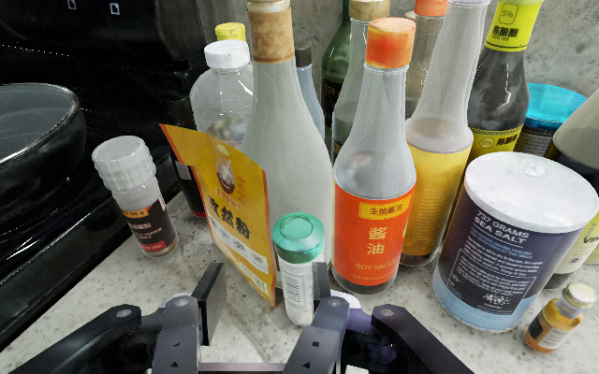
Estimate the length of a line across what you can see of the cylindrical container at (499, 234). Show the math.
Actual size ≈ 16.0 cm
Edge pixels: (446, 312), (552, 160)
Size in the image = √((552 - 446)² + (312 - 160)²) = 185 px
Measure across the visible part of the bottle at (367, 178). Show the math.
Actual size ≈ 6.7 cm
Edge pixels: (331, 178), (416, 178)
Size in the image = 416 - 331 = 85 px
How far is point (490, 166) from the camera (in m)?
0.269
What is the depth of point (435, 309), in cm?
32.7
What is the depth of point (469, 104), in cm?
29.2
